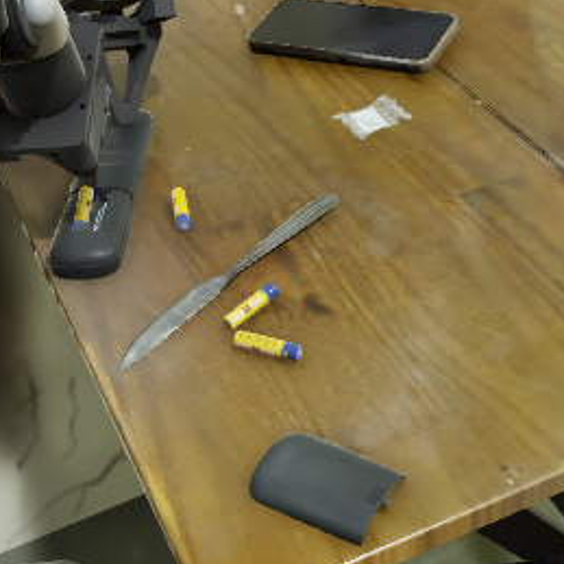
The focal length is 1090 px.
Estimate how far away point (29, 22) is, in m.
0.604
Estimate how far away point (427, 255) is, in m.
0.730
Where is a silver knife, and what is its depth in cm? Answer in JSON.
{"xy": [160, 323], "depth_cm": 71.9}
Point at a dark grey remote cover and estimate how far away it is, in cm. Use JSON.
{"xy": [308, 484], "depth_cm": 59.1}
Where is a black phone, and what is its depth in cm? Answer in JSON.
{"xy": [388, 35], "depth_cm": 92.0}
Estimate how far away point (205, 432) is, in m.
0.647
